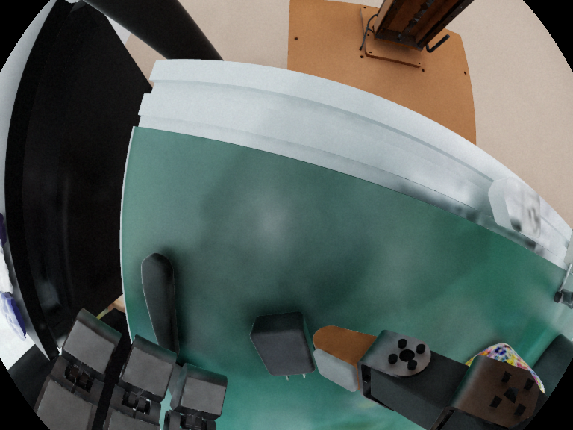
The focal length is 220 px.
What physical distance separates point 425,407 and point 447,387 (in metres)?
0.010

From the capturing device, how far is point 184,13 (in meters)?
0.248

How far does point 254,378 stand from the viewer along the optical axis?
5.77 inches

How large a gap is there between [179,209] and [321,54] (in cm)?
55.4

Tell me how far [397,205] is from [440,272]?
6.0 cm

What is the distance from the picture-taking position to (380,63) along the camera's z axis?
452 mm

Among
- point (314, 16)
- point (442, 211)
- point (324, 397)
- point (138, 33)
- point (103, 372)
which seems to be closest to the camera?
point (103, 372)

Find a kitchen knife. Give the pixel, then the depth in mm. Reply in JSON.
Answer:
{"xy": [161, 305], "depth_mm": 117}

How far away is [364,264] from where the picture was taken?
0.122 metres

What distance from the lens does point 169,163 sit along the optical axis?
0.117m

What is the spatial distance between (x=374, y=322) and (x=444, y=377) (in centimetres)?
8.1

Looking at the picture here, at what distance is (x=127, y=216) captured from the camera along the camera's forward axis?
0.126 m

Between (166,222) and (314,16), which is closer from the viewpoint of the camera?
(166,222)

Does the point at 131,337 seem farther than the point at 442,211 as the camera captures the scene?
Yes

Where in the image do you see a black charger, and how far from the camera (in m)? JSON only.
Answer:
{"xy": [293, 341], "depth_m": 0.111}

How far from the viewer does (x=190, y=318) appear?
137 millimetres

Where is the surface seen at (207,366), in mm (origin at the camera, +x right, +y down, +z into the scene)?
(-67, 129, 148)

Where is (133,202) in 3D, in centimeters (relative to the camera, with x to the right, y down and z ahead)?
(-10.3, -0.8, 12.4)

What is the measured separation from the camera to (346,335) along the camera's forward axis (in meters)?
0.093
